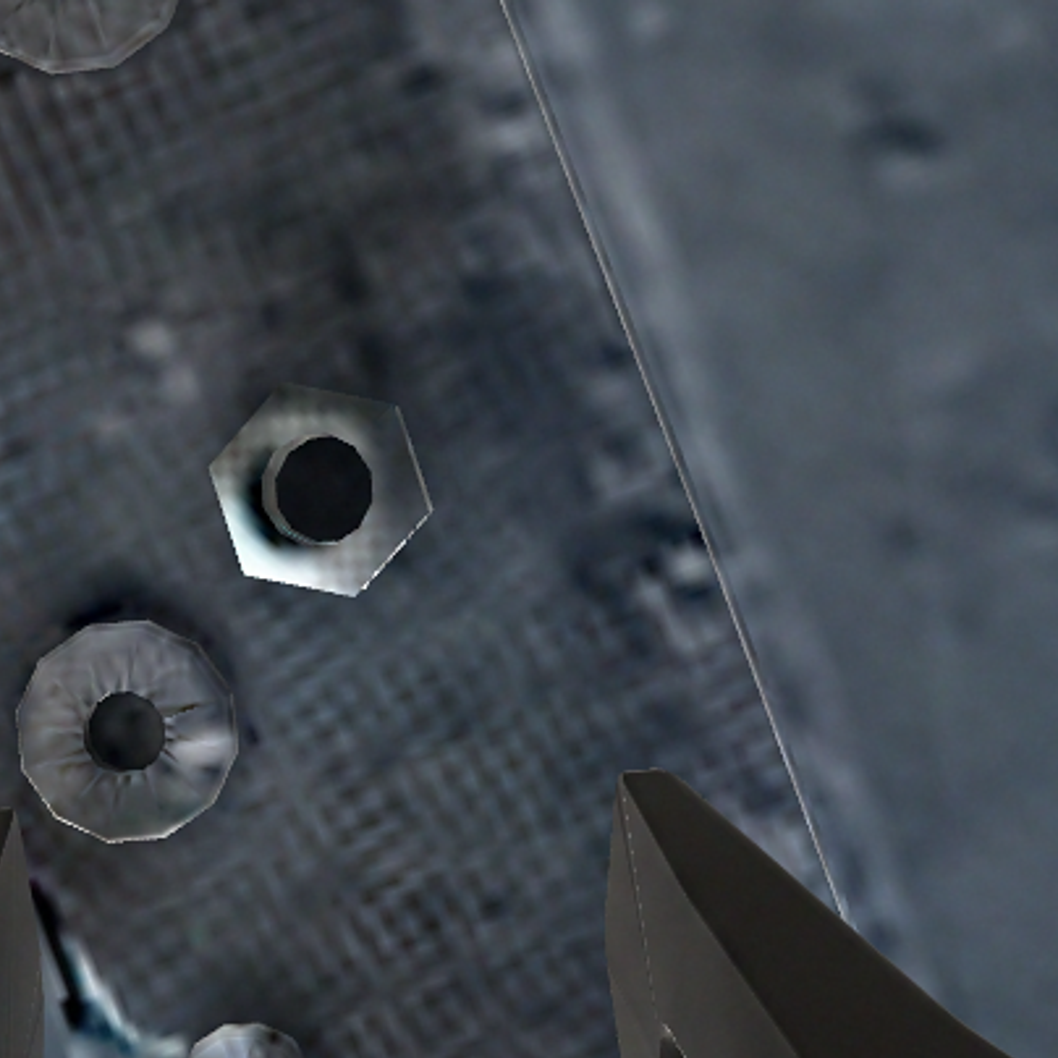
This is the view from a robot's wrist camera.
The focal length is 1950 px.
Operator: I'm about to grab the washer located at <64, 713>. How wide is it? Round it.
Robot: 2 centimetres
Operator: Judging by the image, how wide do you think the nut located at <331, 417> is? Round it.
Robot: 2 centimetres
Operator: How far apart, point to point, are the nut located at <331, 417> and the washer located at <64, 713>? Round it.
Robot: 3 centimetres
